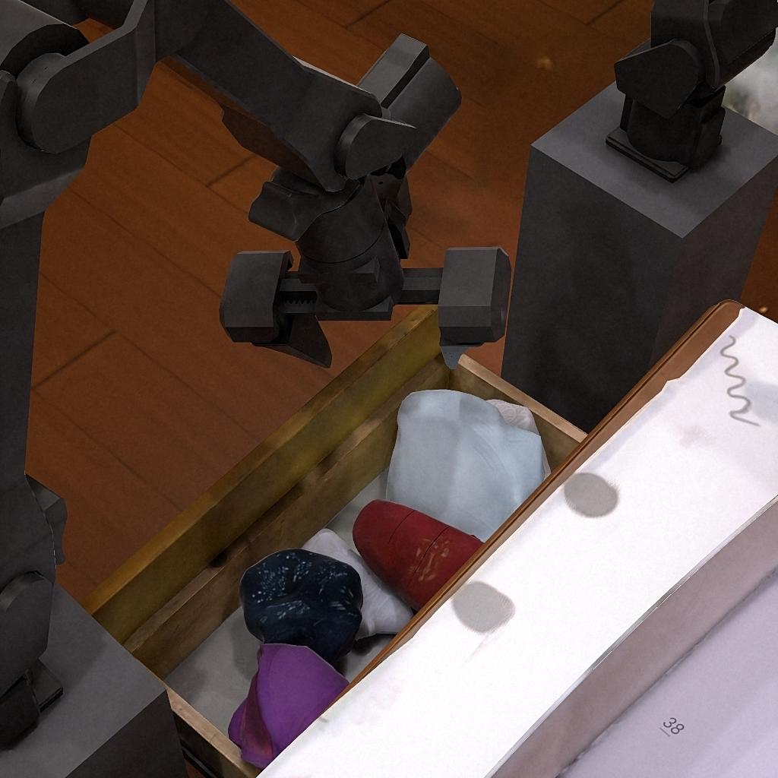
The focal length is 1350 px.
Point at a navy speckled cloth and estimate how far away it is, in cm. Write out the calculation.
Position in the image: (290, 579)
Edge pixels: (240, 581), (361, 621)
Size in the image = √((361 − 240)² + (621 − 581)²) = 127 px
Physical size ≈ 9.4 cm
Distance from the camera = focal length × physical size ÷ size in the image = 1350 × 9.4 ÷ 127 = 99.9 cm
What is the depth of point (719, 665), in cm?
74.9
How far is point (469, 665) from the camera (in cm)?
75.0
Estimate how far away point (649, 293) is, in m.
1.022
